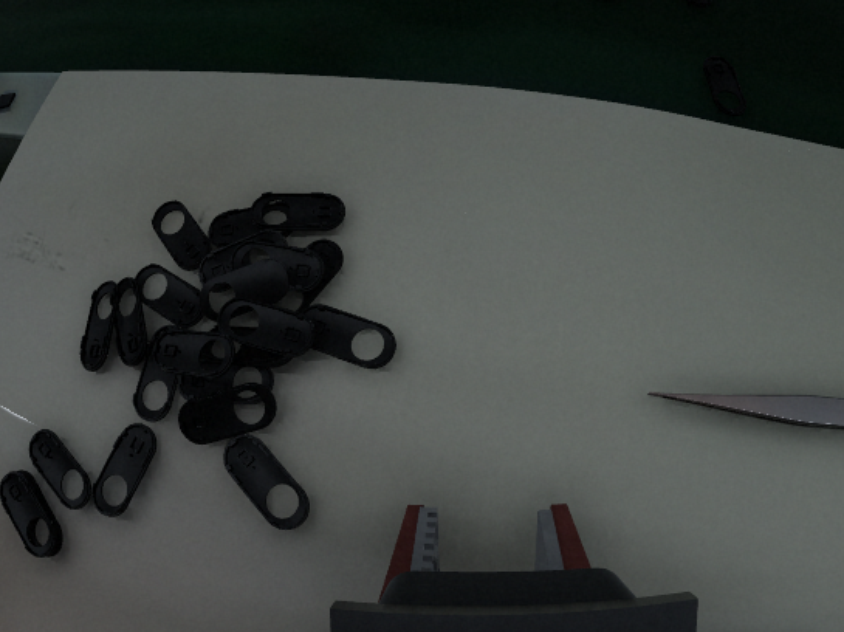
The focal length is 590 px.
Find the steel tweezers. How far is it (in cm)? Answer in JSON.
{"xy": [792, 406], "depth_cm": 15.6}
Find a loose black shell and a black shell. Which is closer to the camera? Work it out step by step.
Loose black shell: pixel (47, 442), depth ≈ 15.4 cm
Black shell: pixel (335, 327), depth ≈ 17.5 cm
Depths: 15.4 < 17.5
Closer to the camera: loose black shell
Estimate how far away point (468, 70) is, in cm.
23.1
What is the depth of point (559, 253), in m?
0.187
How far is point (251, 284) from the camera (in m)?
0.175
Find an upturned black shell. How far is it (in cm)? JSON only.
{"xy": [273, 274], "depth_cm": 17.5}
